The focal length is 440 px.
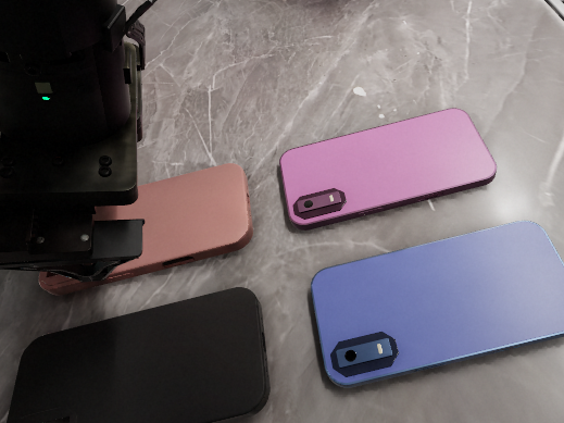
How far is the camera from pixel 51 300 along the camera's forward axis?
323 mm

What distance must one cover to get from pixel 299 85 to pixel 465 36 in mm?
157

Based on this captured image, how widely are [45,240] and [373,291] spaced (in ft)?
0.563

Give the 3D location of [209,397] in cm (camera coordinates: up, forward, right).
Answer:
(-10.1, 24.7, -3.9)

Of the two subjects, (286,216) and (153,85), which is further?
(153,85)

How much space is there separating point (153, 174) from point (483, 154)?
0.255m

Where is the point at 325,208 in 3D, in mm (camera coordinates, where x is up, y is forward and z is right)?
(2, 300, 30)

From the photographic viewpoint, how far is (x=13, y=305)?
0.328 m

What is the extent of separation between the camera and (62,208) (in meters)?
0.216

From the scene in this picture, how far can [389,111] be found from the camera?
35.0 cm

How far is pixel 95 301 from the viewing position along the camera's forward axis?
0.314 metres

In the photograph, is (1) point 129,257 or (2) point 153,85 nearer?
(1) point 129,257

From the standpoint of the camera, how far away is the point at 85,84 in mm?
190

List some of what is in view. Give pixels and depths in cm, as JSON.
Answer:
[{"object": "black phone case", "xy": [183, 386], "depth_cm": 25.4}]

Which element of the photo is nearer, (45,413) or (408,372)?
(408,372)

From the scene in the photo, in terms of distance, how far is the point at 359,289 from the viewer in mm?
263

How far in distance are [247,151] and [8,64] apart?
0.201 meters

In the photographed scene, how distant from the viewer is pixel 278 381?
0.253 m
